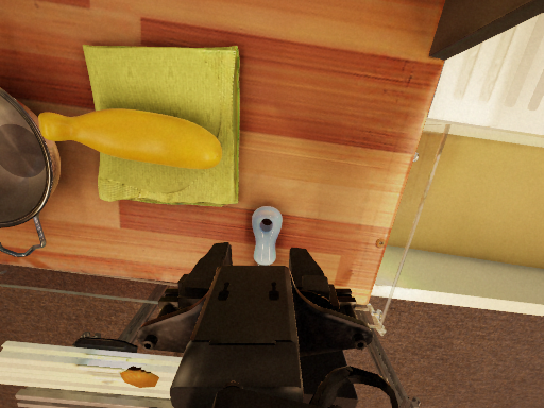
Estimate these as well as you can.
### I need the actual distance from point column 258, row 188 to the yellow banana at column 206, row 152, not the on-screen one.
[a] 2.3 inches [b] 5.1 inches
a

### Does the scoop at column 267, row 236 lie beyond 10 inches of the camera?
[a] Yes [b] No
b

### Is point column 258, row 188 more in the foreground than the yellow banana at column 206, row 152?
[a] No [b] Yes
a

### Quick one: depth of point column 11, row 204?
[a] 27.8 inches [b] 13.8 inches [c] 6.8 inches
c

